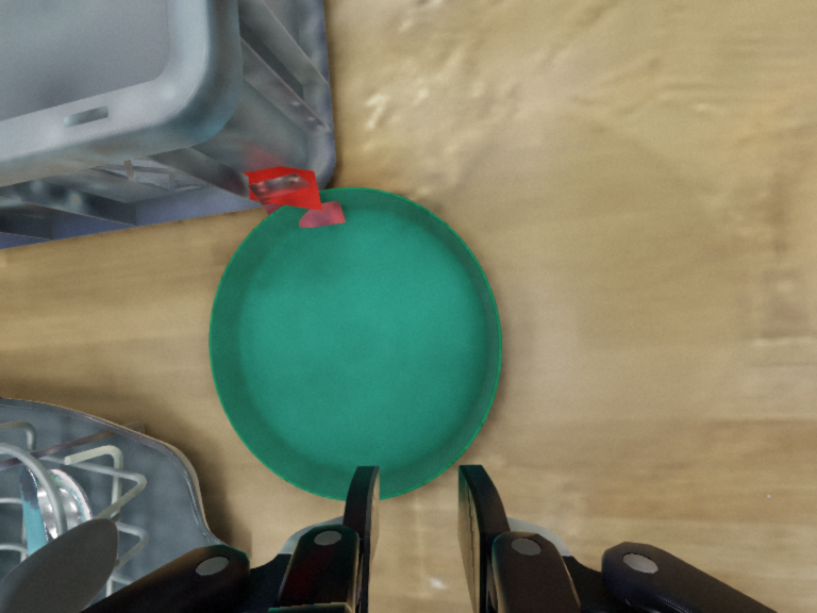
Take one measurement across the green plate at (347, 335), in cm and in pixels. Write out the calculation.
Physical size ≈ 18.6 cm
Opposite edges: (208, 344), (501, 344)
Apparent size = 501 - 208 = 293 px
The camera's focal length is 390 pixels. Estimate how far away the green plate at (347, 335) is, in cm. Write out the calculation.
Distance = focal length × physical size / apparent size = 390 × 18.6 / 293 = 24.8 cm
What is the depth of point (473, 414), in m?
0.225
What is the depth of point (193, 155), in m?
0.200
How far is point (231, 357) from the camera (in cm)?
26.3
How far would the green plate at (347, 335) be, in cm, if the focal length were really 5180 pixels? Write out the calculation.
Distance = focal length × physical size / apparent size = 5180 × 18.6 / 293 = 328.8 cm
